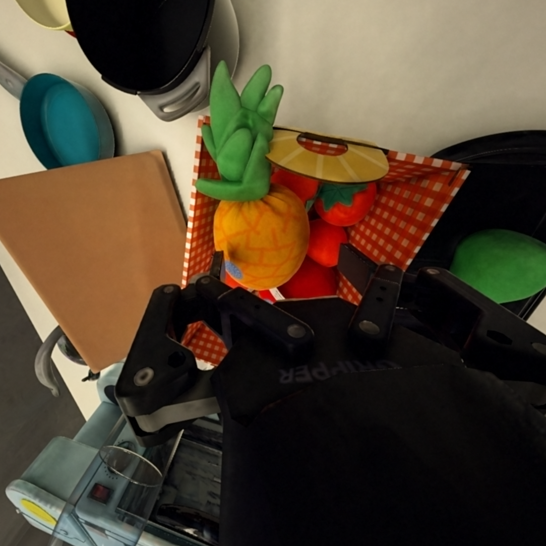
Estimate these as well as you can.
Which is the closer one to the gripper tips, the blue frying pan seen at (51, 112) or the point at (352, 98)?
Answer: the point at (352, 98)
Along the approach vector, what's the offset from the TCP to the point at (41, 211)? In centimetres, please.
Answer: ~6.9 centimeters
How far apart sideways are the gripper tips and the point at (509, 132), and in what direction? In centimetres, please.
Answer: right by 18.8 centimeters
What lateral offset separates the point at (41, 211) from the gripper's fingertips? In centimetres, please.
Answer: left by 23.5 centimeters
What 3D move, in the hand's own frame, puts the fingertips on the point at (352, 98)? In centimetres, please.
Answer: right by 8.0 centimeters; up by 12.1 centimeters; forward by 8.8 centimeters
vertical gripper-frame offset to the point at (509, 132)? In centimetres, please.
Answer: up by 8.8 centimeters
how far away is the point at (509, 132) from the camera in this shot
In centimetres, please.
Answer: ~17.2 centimeters
